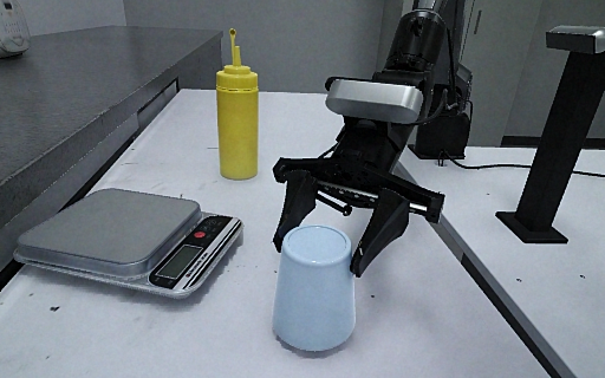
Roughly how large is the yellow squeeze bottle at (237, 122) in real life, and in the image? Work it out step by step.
Physical size ≈ 14.2 cm
Edge pixels: (237, 91), (237, 180)
Apparent size = 180 - 91 = 89 px
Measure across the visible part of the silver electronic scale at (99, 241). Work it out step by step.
Physical size ≈ 19.6 cm
Edge pixels: (47, 219), (220, 257)
Apparent size = √((220 - 47)² + (257 - 219)²) = 177 px
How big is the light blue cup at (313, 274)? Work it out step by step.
Physical size ≈ 10.2 cm
Edge pixels: (313, 224), (313, 350)
Apparent size = 350 - 224 = 126 px
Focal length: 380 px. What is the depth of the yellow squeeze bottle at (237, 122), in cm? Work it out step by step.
Depth = focal length · physical size / apparent size = 380 · 14.2 / 89 = 60.6 cm
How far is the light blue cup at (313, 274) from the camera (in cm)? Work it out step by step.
Depth = focal length · physical size / apparent size = 380 · 10.2 / 126 = 30.8 cm
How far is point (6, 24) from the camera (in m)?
0.966
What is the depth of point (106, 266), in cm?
34.9
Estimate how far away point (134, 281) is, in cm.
34.8
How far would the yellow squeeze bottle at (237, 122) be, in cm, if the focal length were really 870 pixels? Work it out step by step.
Depth = focal length · physical size / apparent size = 870 · 14.2 / 89 = 138.8 cm
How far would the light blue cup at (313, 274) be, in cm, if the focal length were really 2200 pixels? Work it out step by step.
Depth = focal length · physical size / apparent size = 2200 · 10.2 / 126 = 178.1 cm
